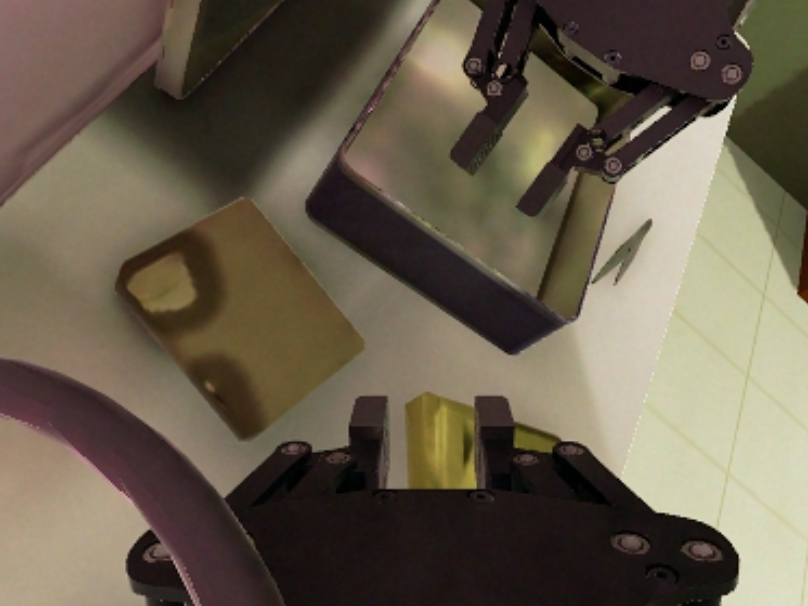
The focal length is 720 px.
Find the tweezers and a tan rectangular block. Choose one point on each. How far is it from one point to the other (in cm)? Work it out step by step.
Tweezers: at (622, 254), depth ~ 45.6 cm
Tan rectangular block: at (204, 319), depth ~ 28.1 cm
Gap in the image plane ~ 21.5 cm
Depth gap = 45.6 - 28.1 = 17.5 cm
Total distance = sqrt(gap in the image plane**2 + depth gap**2) = sqrt(21.5**2 + 17.5**2) = 27.7 cm
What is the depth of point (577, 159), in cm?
23.3
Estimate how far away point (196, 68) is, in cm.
32.3
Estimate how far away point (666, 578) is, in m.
0.100
